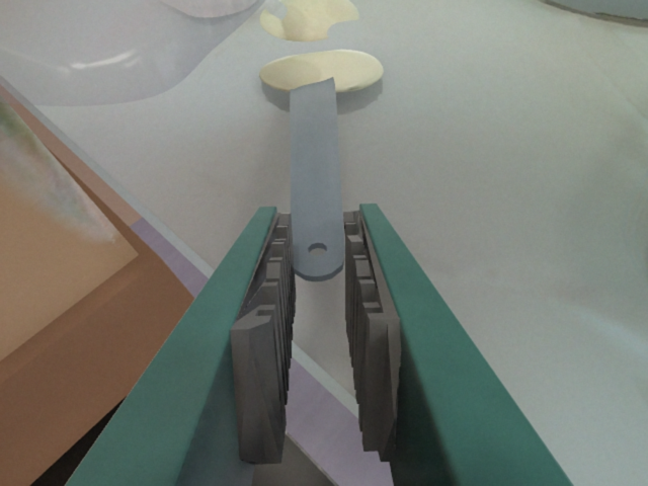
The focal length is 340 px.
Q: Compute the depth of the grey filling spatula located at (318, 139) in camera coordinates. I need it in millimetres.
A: 131
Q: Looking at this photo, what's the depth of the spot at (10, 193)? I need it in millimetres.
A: 245
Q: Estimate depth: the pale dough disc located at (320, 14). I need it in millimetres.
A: 245
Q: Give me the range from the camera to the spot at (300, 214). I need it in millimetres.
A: 95
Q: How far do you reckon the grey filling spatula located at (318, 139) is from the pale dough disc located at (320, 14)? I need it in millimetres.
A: 169
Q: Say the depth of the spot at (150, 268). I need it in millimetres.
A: 369
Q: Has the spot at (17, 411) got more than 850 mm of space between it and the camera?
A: No.
